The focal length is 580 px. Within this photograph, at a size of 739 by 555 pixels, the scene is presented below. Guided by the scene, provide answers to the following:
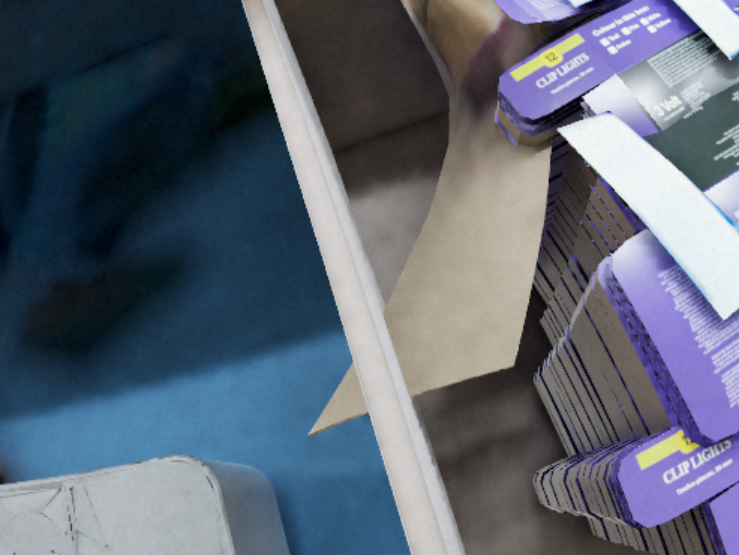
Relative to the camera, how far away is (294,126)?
18.9cm

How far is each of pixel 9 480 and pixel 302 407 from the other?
0.546 meters

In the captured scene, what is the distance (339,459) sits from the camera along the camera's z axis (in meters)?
0.792

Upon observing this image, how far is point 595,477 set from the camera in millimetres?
237

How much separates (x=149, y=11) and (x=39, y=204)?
540 mm

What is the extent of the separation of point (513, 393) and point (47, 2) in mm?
1564

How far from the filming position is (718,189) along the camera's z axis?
22.9 centimetres

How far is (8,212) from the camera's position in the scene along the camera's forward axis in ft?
3.418

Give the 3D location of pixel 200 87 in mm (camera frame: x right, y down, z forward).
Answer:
(-337, -377, 1075)

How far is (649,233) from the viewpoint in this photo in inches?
8.99

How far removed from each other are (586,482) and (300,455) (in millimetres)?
602

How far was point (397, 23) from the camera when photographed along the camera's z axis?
439 mm

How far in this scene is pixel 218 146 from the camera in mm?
1014

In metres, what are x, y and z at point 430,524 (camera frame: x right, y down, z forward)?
(0.017, 0.064, 0.140)

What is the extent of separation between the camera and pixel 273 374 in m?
0.849

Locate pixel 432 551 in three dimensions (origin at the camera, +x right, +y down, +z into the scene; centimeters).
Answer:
(1.7, 7.0, 13.7)

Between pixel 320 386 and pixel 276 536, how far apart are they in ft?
0.782

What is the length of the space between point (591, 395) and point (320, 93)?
33.7 cm
